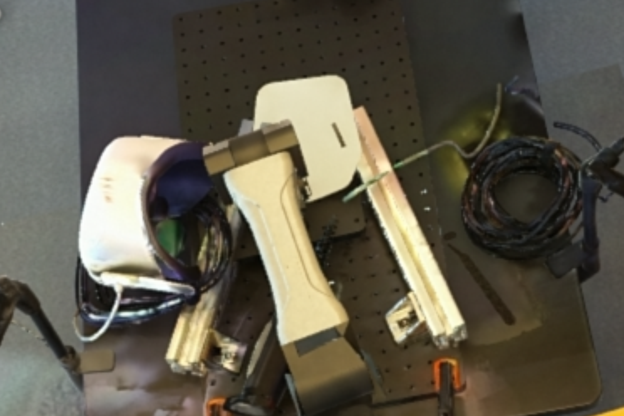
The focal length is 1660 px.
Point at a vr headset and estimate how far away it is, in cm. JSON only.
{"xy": [124, 250], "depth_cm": 188.9}
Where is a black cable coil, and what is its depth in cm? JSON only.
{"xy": [561, 158], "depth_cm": 206.5}
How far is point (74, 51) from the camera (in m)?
3.112
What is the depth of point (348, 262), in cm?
202.5
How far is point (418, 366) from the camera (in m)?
1.948
